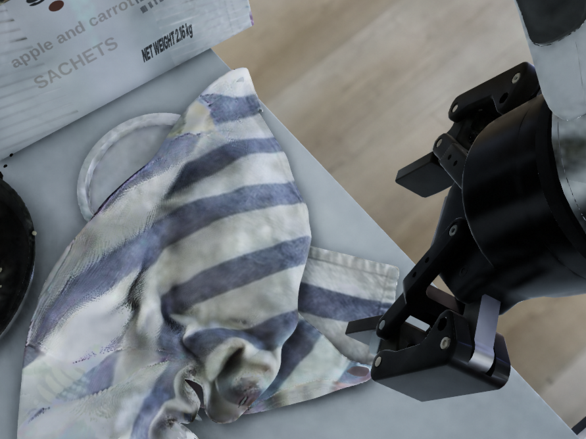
(1) Guess how far the striped cloth seen at (110,339) is from the lens. No need to be exact.
Solution: The camera is 45 centimetres from the striped cloth seen at (110,339).
(2) 20 centimetres — is the surface at (215,170) closer than that to the camera? Write 1 for yes and 0 for no.
Solution: 0
(3) Is the surface at (308,314) at less than 100 centimetres from the camera? Write 1 for yes and 0 for no.
Solution: 1
(4) How far is the striped cloth seen at (110,339) to the surface at (215,170)? No need to be exact.
Solution: I'd say 15 centimetres.
(5) I'd like the distance from the camera to the surface at (112,130). No need to be exact.
Solution: That's 57 centimetres.
